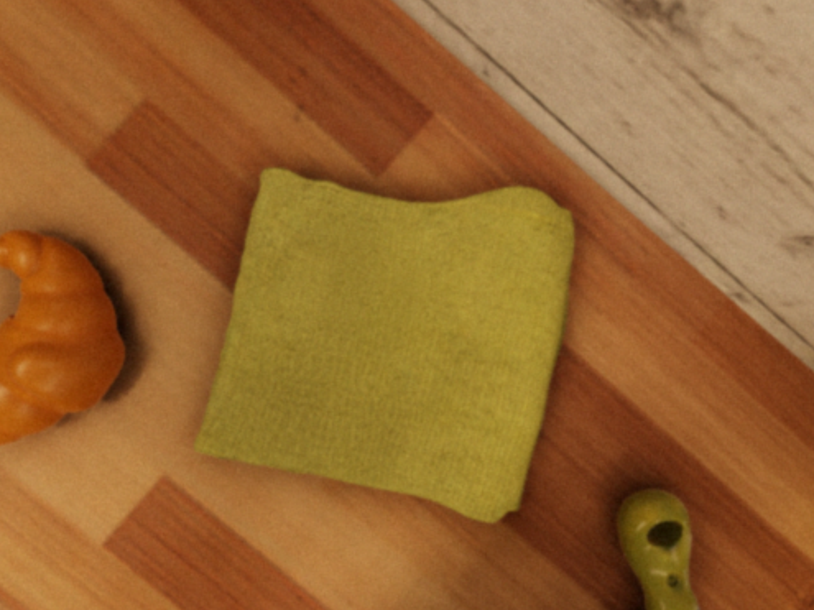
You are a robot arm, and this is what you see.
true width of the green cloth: 4.0 in
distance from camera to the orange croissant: 6.2 in
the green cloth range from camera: 6.8 in
